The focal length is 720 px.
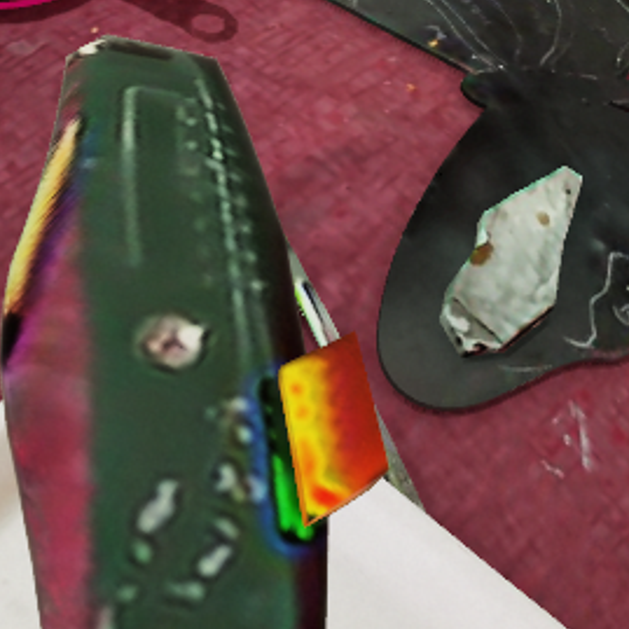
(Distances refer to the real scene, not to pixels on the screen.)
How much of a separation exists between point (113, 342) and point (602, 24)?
1.202 ft

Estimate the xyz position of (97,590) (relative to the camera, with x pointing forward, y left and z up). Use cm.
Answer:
(9.1, 2.9, -3.8)

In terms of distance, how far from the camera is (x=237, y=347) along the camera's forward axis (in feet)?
0.373

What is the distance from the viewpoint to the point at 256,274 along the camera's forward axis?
0.122 metres

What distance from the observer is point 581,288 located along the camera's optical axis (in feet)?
0.914

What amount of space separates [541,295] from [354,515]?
113 millimetres

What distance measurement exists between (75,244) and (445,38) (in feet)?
0.898

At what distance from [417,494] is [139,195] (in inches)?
5.69

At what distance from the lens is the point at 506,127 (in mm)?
314

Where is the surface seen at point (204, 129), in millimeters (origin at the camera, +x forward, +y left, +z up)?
(135, 20, 36)

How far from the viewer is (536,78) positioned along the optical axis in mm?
334

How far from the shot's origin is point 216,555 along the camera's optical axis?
9.6cm

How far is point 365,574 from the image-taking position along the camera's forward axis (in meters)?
0.212

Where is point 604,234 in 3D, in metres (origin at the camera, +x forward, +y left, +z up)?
(0.294, -0.125, 0.035)

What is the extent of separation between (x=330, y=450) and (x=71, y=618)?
44mm

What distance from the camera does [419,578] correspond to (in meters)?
0.207

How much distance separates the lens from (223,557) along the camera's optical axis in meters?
0.096

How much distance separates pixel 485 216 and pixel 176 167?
0.176 m
